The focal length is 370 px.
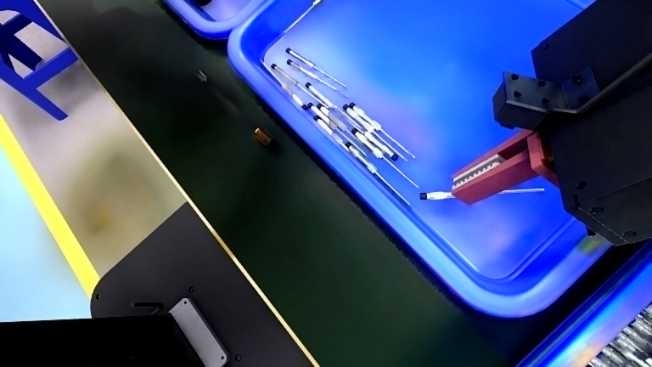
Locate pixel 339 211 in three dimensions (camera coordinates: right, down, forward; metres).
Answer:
(0.013, 0.028, 0.371)

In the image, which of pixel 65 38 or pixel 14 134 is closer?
pixel 65 38

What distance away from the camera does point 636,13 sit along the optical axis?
20.1 centimetres

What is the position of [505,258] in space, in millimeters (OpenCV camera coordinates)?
(155, 65, 324)

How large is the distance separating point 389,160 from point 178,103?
0.262m

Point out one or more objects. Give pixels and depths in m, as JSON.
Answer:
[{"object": "capped rod", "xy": [324, 127], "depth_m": 0.391}]

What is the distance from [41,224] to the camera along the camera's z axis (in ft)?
4.456

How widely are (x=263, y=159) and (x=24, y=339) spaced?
41.0 centimetres

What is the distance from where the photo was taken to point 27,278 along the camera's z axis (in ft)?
4.266

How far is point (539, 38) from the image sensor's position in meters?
0.370

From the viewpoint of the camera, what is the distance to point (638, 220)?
0.576ft

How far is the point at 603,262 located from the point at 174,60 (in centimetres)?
50.2

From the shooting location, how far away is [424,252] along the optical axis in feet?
1.005

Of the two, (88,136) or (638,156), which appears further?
(88,136)

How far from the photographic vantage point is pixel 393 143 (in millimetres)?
375

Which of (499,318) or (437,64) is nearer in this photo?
(499,318)

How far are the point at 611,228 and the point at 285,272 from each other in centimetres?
26.1

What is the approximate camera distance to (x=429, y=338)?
0.321 meters
